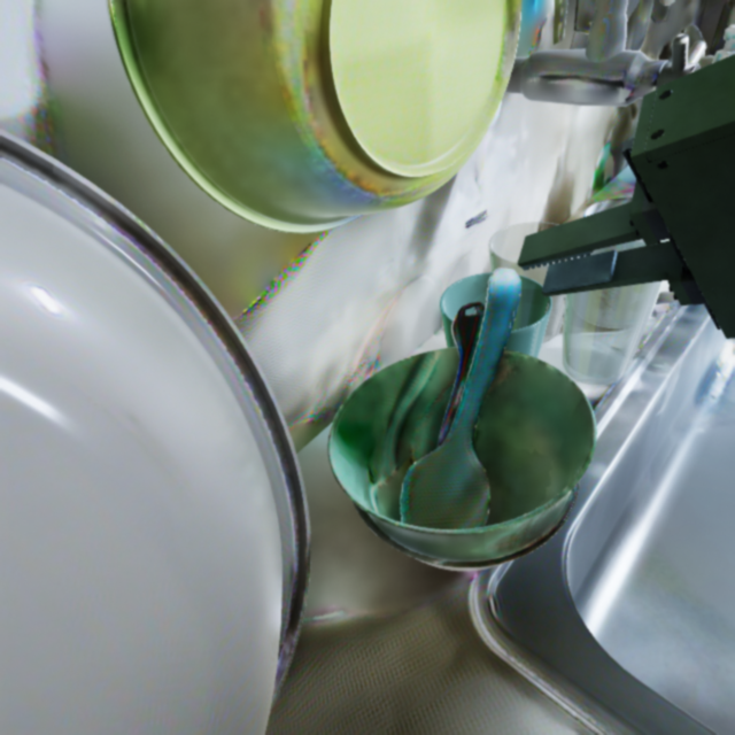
### Is it the case that the dark utensil near [463, 330] lies farther from the camera than the blue-green spatula near [425, 497]? Write 1 for yes and 0 for no.
1

### What's the distance to the spot at [177, 651] from the camera position?
140 millimeters

### distance from camera to the spot at [256, 54]?
172 millimeters

### Which one's nearer, the spot at [244, 261] or the spot at [696, 265]?
The spot at [696, 265]

### Find the depth of the spot at [338, 627].
316 millimeters

### Please tell me the depth of the spot at [157, 142] as seen from the camera.
253 millimeters

